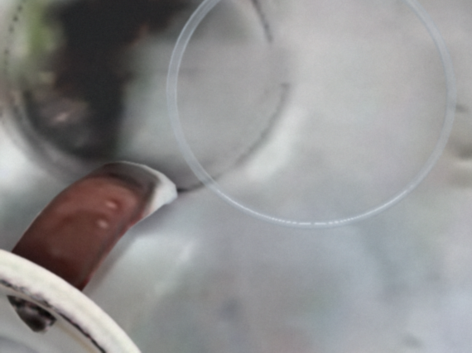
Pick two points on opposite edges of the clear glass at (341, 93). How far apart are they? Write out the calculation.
True size: about 8.0 cm
Opposite edges: (166, 93), (456, 93)
Size in the image = 456 - 166 = 290 px
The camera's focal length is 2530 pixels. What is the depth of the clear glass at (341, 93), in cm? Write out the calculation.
Distance from the camera = focal length * true size / size in the image = 2530 * 8.0 / 290 = 69.8 cm
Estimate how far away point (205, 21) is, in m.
0.711
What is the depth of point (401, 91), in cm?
70.5
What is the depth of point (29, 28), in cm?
70.9
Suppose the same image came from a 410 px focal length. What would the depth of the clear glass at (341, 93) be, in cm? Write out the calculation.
Distance from the camera = focal length * true size / size in the image = 410 * 8.0 / 290 = 11.3 cm
